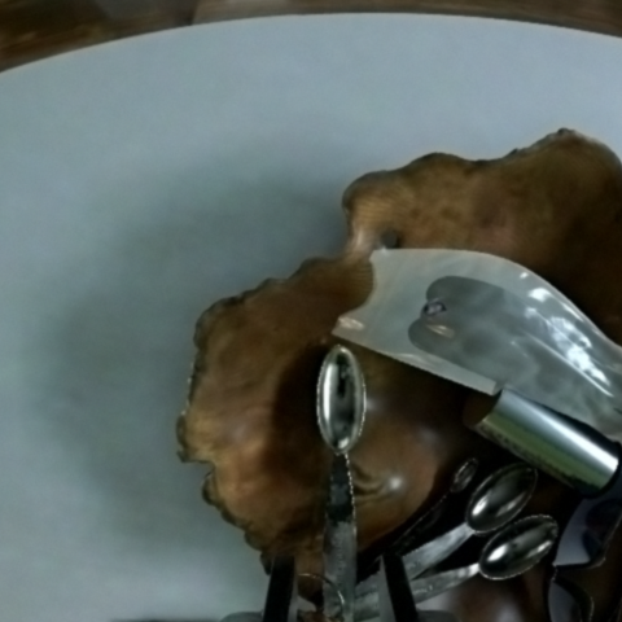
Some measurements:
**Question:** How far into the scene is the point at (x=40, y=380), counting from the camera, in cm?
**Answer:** 23 centimeters.

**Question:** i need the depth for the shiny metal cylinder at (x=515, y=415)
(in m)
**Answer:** 0.18 meters.

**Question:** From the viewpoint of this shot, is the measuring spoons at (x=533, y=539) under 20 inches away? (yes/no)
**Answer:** Yes.

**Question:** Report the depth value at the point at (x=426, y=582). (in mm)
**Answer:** 188 millimeters.

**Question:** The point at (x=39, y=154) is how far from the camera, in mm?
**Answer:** 217 millimeters.

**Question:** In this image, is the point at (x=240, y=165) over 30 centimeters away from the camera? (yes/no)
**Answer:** No.

